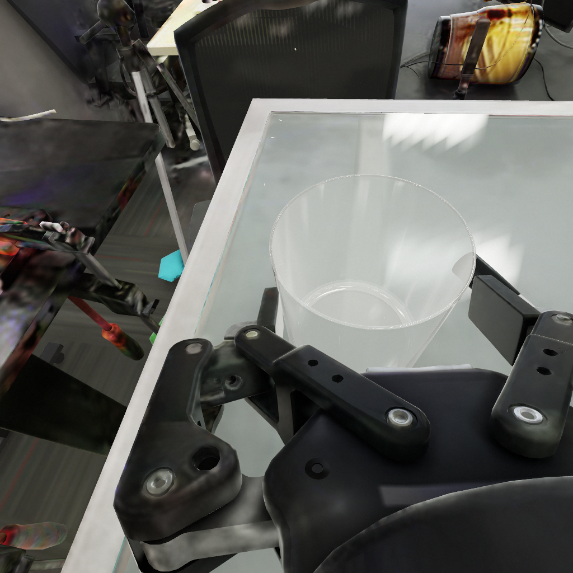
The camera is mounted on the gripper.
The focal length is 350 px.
relative position of the clear cup located at [348, 253] wrt fingertips in gripper coords
Give it in cm. Roughly is fine.
1 cm left; 0 cm up; 4 cm forward

Tell me the horizontal and vertical moves to align the end effector with the spot at [529, 104]. Give it in cm. Roughly is fine.
19 cm right; 9 cm up

Are the gripper and the spot at [250, 140] aligned to within 5 cm? True or false?
false

What advance is still needed to bring the fingertips level with the spot at [529, 104] in cm? Roughly is fine.
23 cm

Robot self-check: advance 15 cm in gripper direction; still short of the spot at [116, 148]? True or false?
true

